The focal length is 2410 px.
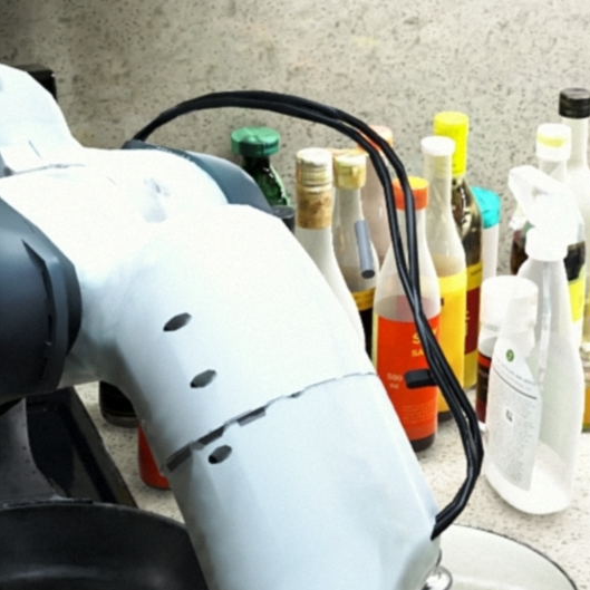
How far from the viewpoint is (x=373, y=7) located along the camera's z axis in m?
2.21

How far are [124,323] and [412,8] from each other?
1.16m

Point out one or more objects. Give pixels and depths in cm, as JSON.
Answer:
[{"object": "clear spray bottle", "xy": [519, 470], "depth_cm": 200.2}]

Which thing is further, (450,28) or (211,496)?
(450,28)

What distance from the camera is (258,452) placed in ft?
3.51

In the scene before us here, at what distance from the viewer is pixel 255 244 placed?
1105mm

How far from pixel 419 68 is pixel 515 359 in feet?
1.22

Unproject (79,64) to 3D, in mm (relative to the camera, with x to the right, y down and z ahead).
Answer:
(-191, -205, 2147)

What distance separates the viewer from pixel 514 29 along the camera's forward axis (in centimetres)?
226.9

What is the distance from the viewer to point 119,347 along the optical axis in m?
1.12

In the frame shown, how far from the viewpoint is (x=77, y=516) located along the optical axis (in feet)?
5.92

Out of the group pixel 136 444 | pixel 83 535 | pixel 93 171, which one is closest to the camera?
pixel 93 171

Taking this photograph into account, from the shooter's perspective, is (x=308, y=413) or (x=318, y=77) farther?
(x=318, y=77)

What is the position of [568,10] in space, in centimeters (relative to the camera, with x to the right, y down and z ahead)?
(25.8, -26.9, 227.9)

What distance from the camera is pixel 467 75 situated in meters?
2.27

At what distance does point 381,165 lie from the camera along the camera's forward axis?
119.8 centimetres

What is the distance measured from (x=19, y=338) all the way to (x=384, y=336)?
979mm

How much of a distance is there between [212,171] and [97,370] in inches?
5.52
